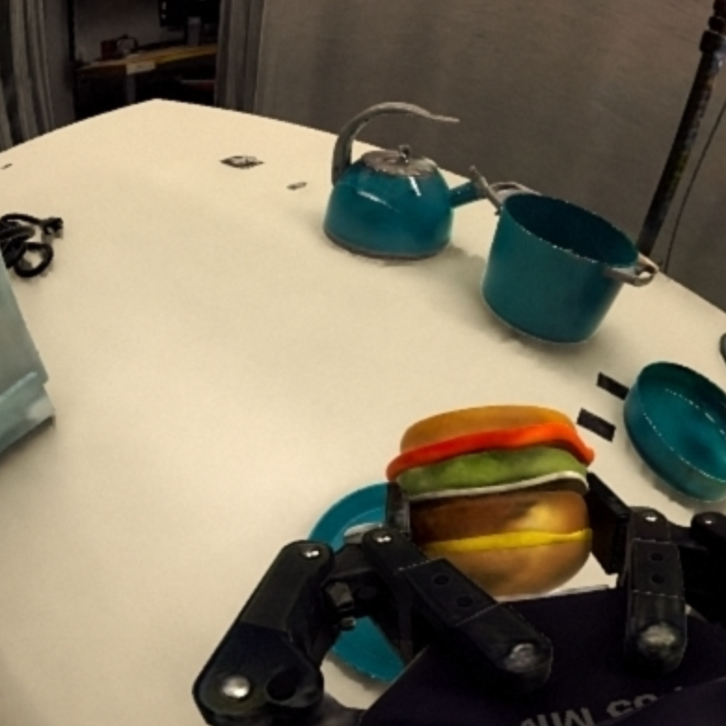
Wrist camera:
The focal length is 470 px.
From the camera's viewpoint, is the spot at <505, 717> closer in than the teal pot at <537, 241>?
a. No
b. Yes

b

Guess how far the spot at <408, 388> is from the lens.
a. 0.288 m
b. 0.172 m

a

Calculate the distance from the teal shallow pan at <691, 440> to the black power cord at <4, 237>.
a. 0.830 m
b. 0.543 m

b

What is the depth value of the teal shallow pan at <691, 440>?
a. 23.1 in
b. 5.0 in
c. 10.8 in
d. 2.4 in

c

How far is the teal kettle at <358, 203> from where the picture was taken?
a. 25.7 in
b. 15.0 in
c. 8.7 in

b

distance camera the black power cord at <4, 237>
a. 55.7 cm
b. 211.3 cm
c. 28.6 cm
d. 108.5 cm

c

